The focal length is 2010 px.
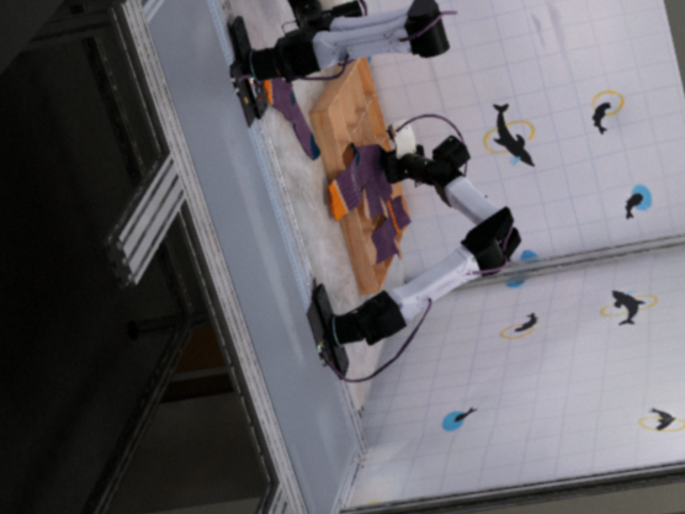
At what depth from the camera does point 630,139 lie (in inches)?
189.42

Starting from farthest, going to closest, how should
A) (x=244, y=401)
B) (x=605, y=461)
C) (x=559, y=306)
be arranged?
(x=559, y=306) → (x=605, y=461) → (x=244, y=401)

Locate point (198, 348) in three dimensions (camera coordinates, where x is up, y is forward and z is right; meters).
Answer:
(-0.254, 5.609, -0.399)

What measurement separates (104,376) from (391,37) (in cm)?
151.5

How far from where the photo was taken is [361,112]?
4.717 meters

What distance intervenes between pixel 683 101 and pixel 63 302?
156.1 cm

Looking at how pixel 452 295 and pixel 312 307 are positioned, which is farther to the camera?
pixel 452 295

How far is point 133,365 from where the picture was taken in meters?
5.247

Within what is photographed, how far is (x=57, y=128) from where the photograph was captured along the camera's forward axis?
503.2 cm

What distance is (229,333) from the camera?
12.096ft

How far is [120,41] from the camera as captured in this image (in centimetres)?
347.0

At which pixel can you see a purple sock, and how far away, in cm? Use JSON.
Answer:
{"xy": [282, 90], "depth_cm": 423.9}

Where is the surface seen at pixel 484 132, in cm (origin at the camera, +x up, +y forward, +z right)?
(30.1, 486.6, 34.4)

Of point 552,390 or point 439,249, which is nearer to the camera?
point 552,390

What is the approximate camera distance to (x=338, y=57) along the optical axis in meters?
3.964

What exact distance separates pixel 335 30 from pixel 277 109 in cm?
25.5

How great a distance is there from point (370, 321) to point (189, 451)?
3.410 ft

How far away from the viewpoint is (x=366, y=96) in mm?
4830
